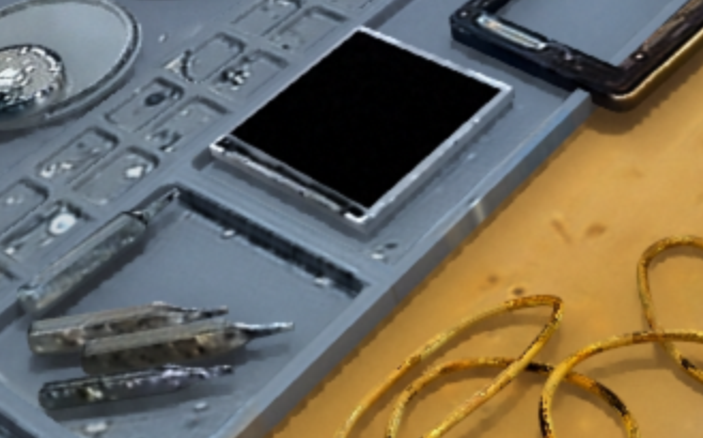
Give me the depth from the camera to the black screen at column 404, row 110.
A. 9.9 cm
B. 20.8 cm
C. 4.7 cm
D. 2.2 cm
B. 20.8 cm

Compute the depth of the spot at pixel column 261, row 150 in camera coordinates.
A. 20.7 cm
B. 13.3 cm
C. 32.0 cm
A. 20.7 cm

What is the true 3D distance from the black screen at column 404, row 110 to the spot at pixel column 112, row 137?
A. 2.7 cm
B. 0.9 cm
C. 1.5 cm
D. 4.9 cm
D. 4.9 cm

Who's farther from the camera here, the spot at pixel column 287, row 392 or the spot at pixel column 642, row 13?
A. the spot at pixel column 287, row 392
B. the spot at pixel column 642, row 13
B. the spot at pixel column 642, row 13

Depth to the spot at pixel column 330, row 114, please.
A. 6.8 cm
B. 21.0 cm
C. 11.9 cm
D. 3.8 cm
B. 21.0 cm

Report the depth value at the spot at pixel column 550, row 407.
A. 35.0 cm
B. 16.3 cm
B. 16.3 cm

